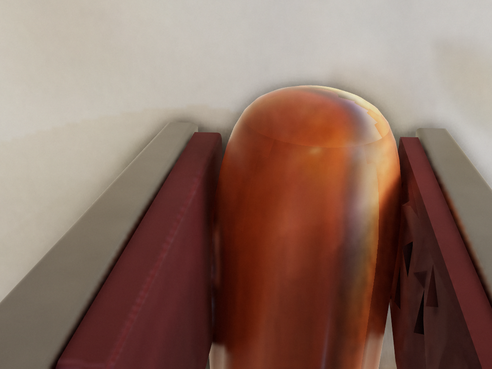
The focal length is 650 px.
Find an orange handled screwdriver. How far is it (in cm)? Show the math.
Pixel: (310, 298)
Opposite edges: (212, 225), (400, 230)
Size in pixels = √((400 − 212)² + (230 − 225)²) = 188 px
Actual size ≈ 1.9 cm
Distance from the camera = focal length × actual size ÷ size in pixels = 650 × 1.9 ÷ 188 = 6.6 cm
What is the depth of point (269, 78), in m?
0.075
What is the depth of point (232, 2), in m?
0.073
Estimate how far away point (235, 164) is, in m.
0.062
